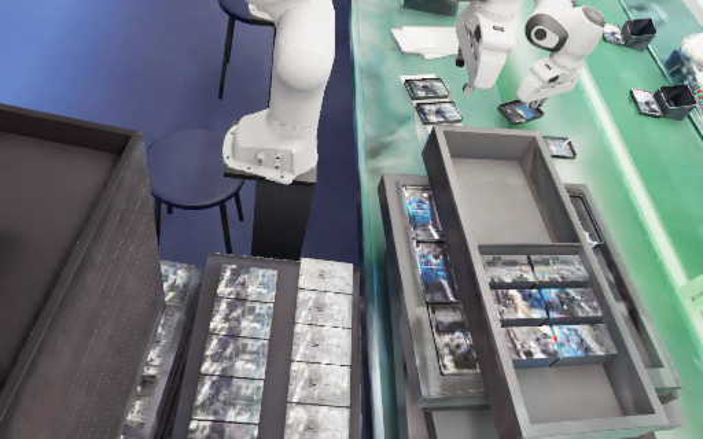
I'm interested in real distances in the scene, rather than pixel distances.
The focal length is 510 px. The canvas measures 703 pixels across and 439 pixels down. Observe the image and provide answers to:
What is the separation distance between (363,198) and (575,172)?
650mm

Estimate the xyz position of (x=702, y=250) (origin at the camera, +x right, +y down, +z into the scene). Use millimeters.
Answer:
(928, 82, 1338)

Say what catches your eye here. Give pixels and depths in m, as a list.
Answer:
- flat rectangular component (438, 261): 0.862 m
- dark grey tray (272, 386): 0.859 m

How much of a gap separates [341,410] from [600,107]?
1.294 m

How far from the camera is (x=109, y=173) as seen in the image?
26.24 inches

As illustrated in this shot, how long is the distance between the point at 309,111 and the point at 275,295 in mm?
385

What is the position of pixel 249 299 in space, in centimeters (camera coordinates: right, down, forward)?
(-19.0, 14.9, 94.2)

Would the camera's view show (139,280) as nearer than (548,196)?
Yes

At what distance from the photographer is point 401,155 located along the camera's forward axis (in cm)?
130.8

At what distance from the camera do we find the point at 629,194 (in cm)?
141.3

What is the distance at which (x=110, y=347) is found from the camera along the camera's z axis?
703 mm

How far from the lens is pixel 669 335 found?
45.38 inches

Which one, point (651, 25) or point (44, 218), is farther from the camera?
point (651, 25)

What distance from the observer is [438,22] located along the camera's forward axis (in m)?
1.724

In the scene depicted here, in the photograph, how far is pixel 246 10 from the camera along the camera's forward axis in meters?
2.034

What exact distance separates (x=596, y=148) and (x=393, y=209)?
0.910m

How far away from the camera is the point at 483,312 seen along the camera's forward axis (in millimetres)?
740

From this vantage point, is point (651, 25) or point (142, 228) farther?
point (651, 25)
